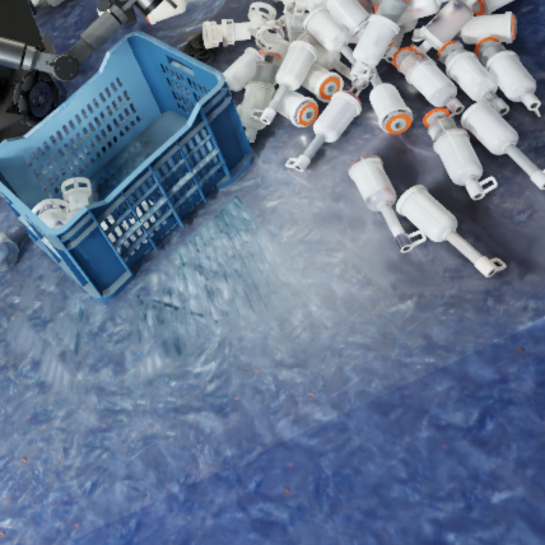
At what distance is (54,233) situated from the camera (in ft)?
5.364

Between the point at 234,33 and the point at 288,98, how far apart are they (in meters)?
0.375

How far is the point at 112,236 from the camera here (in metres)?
1.798

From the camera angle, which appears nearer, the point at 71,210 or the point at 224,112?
the point at 224,112

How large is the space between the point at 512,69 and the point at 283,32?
25.60 inches

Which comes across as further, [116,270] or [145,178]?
[116,270]

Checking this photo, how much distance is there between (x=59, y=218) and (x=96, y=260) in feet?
0.681

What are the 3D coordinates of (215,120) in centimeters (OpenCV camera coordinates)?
(-13.4, -37.0, 183.6)

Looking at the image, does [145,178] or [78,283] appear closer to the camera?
[145,178]

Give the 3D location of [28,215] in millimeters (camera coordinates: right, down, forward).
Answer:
(-554, -122, 1678)

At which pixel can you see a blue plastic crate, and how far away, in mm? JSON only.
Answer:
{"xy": [159, 154], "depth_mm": 1735}

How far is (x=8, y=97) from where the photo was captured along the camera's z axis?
2.151 metres

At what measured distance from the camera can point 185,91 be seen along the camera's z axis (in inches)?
78.55

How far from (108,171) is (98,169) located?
0.113ft

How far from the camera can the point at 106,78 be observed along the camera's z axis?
6.415 ft

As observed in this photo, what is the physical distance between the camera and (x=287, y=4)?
7.101 ft

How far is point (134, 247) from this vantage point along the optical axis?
184.9cm

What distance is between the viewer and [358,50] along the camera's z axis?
195.9 centimetres
